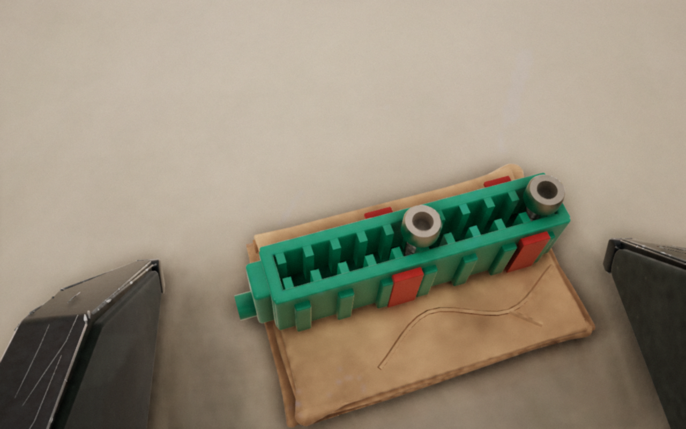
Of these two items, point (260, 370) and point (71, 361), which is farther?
point (260, 370)

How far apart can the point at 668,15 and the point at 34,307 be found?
139 mm

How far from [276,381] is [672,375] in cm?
5.6

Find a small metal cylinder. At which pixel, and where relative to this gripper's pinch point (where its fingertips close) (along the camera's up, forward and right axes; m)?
(547, 193), offset (0.011, -0.008, 0.023)

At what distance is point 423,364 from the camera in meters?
0.10

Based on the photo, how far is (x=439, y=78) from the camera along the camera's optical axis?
0.430ft

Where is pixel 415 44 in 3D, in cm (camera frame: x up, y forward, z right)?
(3.5, 13.5, 1.5)

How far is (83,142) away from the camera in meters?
0.12

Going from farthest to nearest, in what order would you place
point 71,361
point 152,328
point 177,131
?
point 177,131 → point 152,328 → point 71,361

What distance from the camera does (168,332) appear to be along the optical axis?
10.3cm

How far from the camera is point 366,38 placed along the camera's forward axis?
0.445 ft

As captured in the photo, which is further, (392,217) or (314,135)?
(314,135)

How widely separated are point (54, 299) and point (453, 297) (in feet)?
0.19

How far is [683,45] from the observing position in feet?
0.45

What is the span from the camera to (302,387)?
0.09 meters

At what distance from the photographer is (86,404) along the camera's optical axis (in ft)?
0.21

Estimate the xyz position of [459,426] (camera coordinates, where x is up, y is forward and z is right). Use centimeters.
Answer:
(-3.1, 9.7, 1.7)

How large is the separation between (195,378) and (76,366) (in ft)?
0.12
